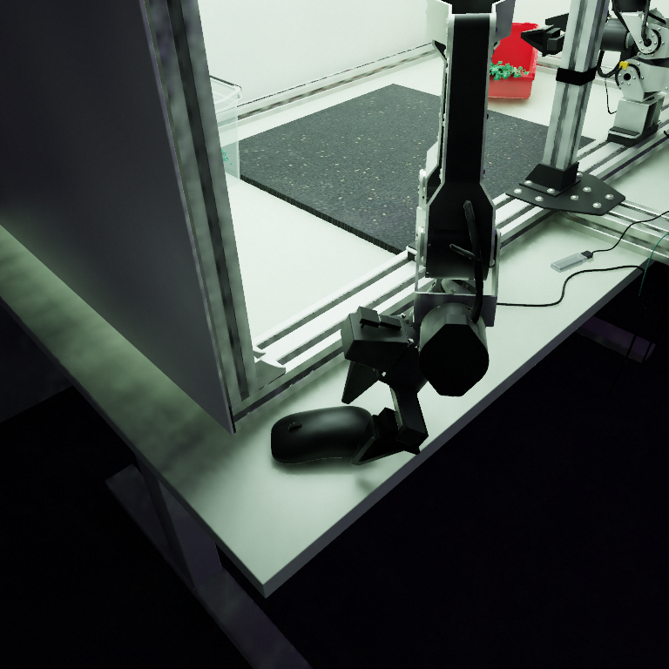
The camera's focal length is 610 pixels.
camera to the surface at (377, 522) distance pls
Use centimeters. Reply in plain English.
I'd say 145.9 cm.

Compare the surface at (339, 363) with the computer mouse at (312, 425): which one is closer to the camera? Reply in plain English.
The computer mouse at (312, 425) is in front.

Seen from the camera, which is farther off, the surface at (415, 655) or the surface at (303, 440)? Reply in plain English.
The surface at (415, 655) is further.

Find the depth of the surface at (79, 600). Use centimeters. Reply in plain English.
133.4 cm from the camera.

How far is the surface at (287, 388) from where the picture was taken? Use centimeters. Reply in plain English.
Looks like 73.4 cm.

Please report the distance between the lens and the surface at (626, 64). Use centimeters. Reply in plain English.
Roughly 112.0 cm.

